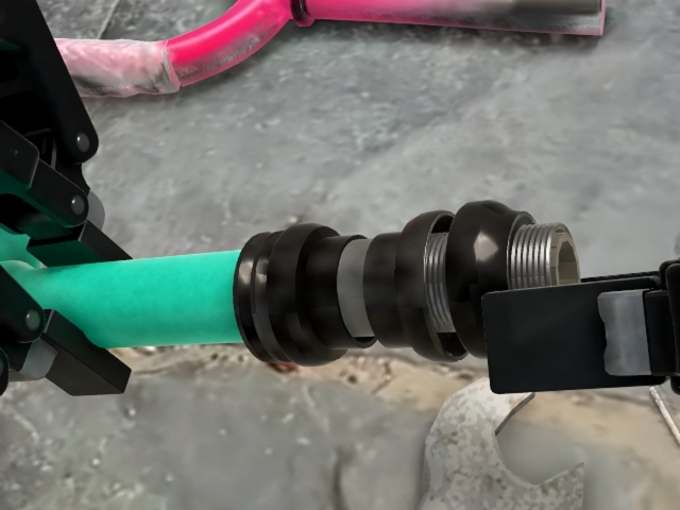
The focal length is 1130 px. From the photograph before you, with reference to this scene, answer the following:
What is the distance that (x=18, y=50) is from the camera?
31.6 cm

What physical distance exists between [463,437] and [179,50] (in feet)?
0.834

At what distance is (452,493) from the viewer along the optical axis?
0.450 meters

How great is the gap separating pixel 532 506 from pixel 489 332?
0.218m

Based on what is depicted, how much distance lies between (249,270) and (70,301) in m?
0.062

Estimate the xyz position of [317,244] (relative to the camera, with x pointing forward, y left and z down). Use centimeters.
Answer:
(29.3, 0.6, -0.3)

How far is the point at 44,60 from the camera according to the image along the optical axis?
320 mm

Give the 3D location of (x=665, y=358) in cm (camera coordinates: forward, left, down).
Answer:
(21.4, -6.2, 2.0)

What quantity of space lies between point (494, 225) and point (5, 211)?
15.0cm

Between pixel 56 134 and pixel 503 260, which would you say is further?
pixel 56 134

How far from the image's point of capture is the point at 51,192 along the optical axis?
0.317 metres

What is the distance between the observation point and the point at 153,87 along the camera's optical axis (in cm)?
58.8

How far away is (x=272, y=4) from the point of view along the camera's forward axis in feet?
1.947

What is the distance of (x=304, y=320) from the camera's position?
287mm

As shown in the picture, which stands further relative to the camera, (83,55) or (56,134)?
(83,55)

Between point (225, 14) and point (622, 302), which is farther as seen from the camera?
point (225, 14)

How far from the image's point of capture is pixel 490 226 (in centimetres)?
26.5
